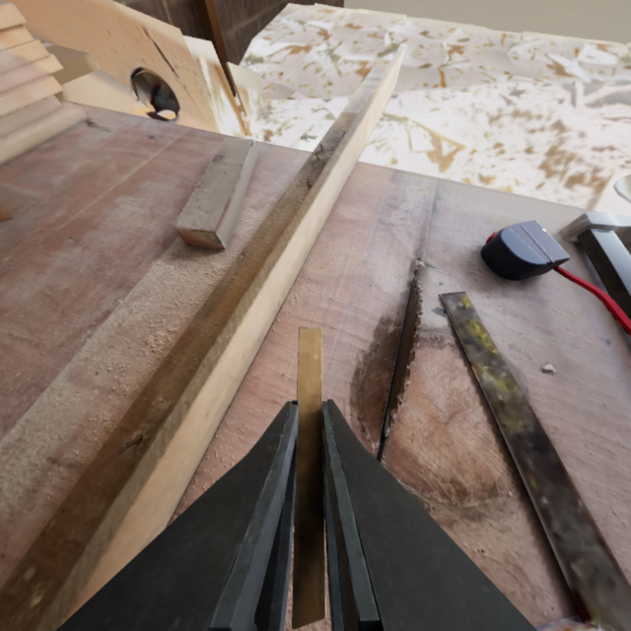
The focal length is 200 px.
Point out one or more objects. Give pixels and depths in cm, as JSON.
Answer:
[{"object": "short wooden stick", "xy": [311, 479], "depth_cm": 7.6}, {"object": "wooden block", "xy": [208, 204], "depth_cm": 27.4}, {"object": "wooden boards", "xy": [18, 123], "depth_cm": 36.5}, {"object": "long wooden strip", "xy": [147, 452], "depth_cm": 12.0}]

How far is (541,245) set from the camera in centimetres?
25.1

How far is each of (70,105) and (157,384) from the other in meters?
0.660

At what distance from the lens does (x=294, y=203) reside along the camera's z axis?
27.7 cm

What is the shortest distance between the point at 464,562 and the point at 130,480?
0.165m

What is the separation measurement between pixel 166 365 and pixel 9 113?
1.986 ft

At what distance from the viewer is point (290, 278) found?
239 millimetres

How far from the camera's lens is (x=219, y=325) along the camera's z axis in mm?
198

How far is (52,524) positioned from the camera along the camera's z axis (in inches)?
5.33

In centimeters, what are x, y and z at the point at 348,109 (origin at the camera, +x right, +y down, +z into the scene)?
(6.7, -41.4, 39.8)

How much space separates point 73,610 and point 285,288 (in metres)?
0.238

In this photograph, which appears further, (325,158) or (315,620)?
(325,158)

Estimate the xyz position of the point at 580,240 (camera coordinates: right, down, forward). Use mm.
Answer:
(381, -109, 285)

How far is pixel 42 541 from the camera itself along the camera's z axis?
0.432ft

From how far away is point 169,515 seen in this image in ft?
0.513

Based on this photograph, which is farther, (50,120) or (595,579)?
(50,120)

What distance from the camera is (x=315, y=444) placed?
0.081m

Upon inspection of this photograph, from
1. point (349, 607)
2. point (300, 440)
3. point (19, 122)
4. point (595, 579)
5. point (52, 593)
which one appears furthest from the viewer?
point (19, 122)
